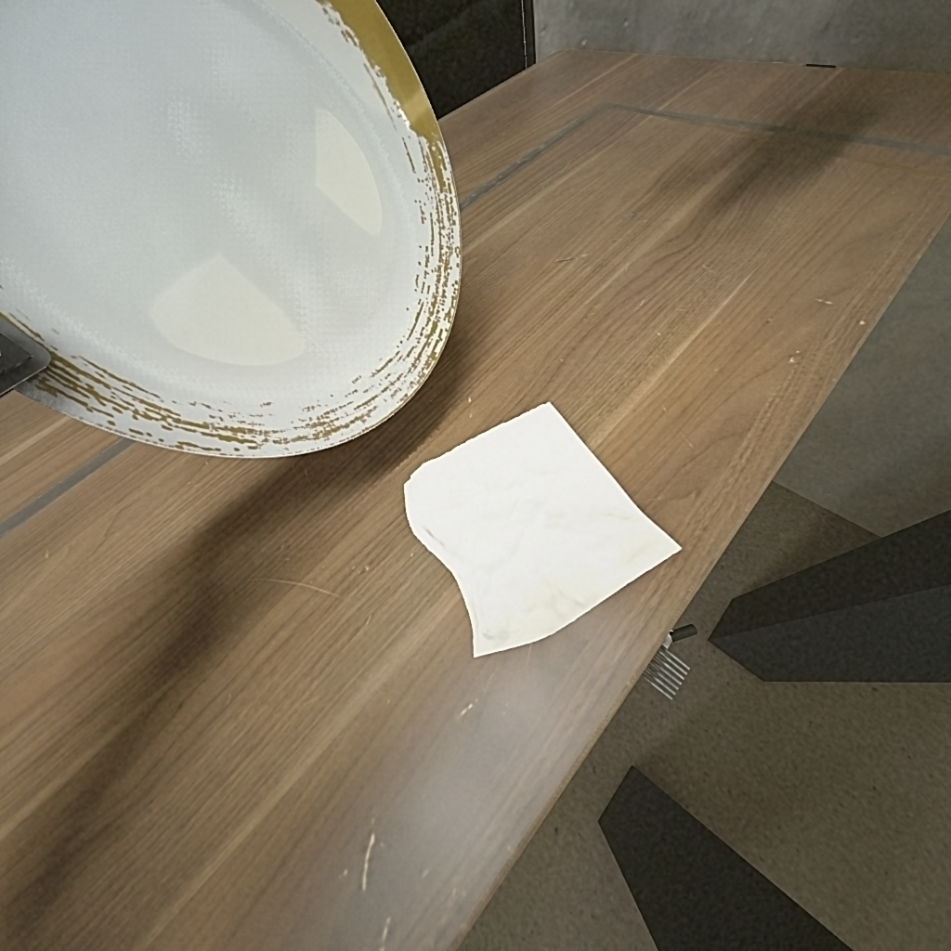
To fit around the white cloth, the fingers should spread 13.6 cm.
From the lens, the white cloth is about 24.5 cm away.
